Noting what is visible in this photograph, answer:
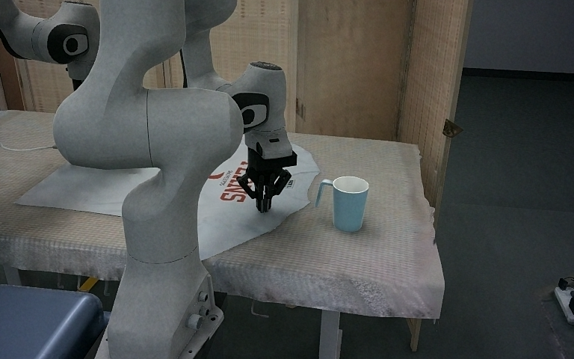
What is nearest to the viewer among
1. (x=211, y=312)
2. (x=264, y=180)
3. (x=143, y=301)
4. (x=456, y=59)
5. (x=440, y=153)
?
(x=143, y=301)

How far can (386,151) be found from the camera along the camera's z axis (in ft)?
5.121

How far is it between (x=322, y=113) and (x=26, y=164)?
91.7 centimetres

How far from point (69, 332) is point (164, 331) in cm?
18.9

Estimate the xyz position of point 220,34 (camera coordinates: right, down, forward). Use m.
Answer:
(-0.215, -0.473, 1.690)

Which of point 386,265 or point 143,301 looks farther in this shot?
point 386,265

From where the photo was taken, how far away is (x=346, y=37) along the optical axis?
1.694m

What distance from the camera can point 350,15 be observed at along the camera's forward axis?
65.70 inches

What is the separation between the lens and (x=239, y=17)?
163.7cm

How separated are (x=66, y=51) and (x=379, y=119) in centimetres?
115.0

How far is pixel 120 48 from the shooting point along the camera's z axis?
65.8 centimetres

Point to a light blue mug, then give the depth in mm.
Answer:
(353, 210), 1123 mm

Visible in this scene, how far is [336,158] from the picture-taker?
150.9 cm

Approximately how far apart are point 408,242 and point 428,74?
744 mm

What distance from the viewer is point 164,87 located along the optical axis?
6.148 ft

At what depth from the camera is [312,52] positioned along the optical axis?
1636 millimetres

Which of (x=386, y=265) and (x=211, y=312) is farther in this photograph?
(x=386, y=265)

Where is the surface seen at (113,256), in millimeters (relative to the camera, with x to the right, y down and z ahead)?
(-362, 160, 1083)
